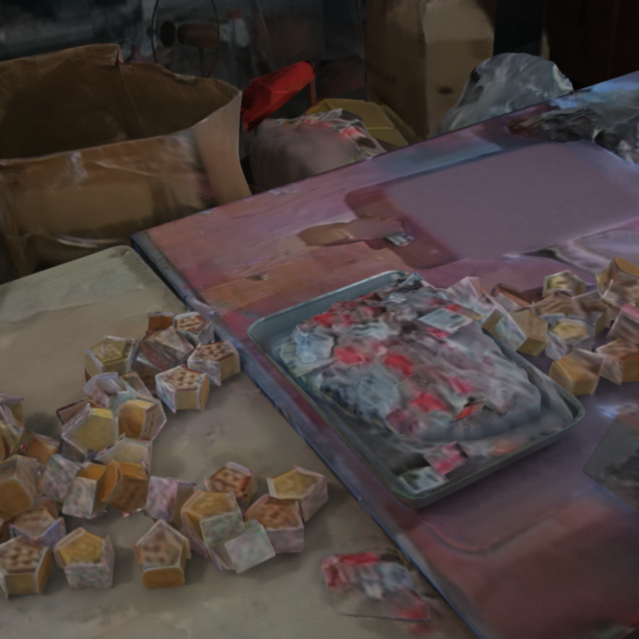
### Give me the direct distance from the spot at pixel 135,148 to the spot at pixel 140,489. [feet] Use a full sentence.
In the real scene, the spot at pixel 135,148 and the spot at pixel 140,489 are separated by 2.7ft, point to point.

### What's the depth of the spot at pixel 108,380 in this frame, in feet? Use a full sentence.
Looking through the camera, the spot at pixel 108,380 is about 4.8ft away.

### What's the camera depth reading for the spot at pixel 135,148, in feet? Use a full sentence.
The depth of the spot at pixel 135,148 is 6.3ft.

